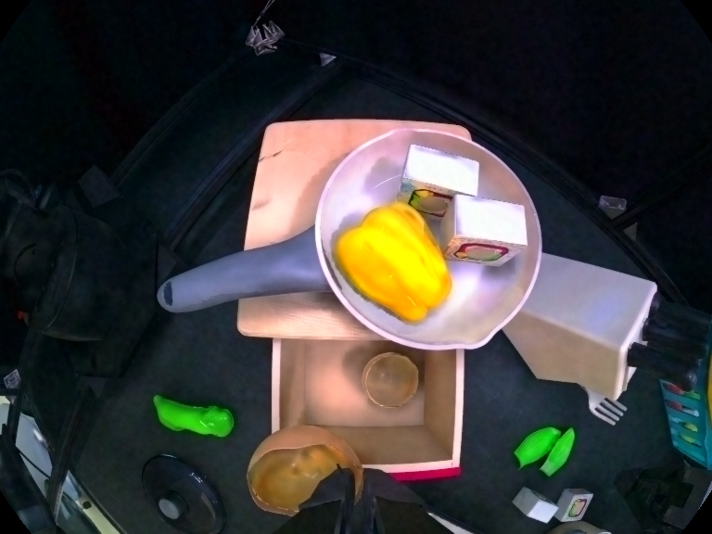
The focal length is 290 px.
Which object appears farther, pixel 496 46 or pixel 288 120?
pixel 288 120

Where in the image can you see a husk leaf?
[564, 451]

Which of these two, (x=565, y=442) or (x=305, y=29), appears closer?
(x=565, y=442)

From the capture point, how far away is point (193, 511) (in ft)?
0.635

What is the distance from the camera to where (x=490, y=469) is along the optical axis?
8.55 inches

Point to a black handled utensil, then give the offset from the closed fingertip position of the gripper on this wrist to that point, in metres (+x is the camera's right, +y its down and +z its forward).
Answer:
[647,362], offset (0.172, -0.025, 0.006)

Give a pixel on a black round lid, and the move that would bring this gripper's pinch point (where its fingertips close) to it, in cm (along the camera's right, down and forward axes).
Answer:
[173,480], offset (-19.3, 14.4, 10.6)

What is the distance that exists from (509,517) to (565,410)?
13.5 cm

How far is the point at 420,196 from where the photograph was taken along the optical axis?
14.0 centimetres

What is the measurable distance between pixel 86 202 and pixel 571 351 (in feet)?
1.769

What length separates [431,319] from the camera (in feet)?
0.479

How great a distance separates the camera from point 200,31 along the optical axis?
0.270m

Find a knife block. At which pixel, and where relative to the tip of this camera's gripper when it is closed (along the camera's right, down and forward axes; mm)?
(582, 328), offset (150, -40, 52)

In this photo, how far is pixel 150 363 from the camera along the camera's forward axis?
0.247 m

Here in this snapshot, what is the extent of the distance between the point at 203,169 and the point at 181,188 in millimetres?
37

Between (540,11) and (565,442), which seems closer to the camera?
(540,11)

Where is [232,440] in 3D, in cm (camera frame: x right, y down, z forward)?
(-12.1, 16.9, 22.9)

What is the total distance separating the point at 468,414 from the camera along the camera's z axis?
0.234m

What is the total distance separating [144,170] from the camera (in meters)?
0.314

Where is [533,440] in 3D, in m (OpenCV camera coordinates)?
(0.180, 0.176, 0.217)

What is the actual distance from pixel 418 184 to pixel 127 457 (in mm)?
413

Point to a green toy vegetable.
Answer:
[532,451]
